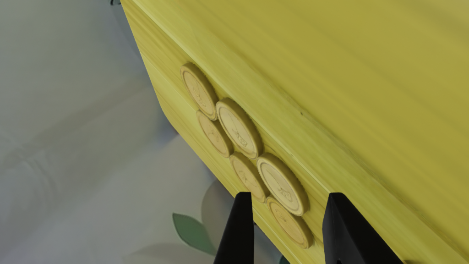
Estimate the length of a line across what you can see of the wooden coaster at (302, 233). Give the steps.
True size ≈ 7.8 cm
Edge pixels: (266, 198), (312, 244)
Size in pixels = sqrt((312 - 266)^2 + (244 - 198)^2) = 65 px
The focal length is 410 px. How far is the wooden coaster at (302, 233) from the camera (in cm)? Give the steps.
Distance from the camera = focal length * true size / size in pixels = 410 * 7.8 / 65 = 49.2 cm
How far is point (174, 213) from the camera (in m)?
0.735
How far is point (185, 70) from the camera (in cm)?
49.8
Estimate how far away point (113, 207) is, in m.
0.756
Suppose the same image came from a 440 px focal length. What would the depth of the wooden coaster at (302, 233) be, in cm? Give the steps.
Distance from the camera = focal length * true size / size in pixels = 440 * 7.8 / 65 = 52.8 cm
